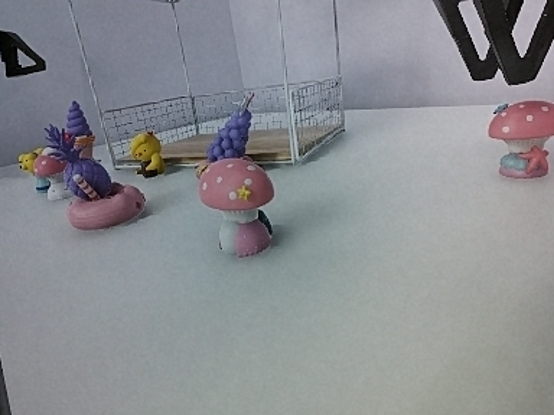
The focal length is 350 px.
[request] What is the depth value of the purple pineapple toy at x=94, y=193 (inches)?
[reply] 11.5
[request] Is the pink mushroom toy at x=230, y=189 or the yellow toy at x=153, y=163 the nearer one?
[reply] pink mushroom toy
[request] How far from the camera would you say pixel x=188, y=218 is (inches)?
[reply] 11.5
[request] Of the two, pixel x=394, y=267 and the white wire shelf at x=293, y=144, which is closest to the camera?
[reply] pixel x=394, y=267
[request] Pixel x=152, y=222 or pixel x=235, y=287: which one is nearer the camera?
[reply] pixel x=235, y=287
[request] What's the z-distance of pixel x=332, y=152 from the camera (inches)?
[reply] 17.3
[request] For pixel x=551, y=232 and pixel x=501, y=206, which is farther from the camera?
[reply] pixel x=501, y=206
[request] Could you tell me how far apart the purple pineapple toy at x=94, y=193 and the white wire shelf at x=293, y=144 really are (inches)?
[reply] 7.9
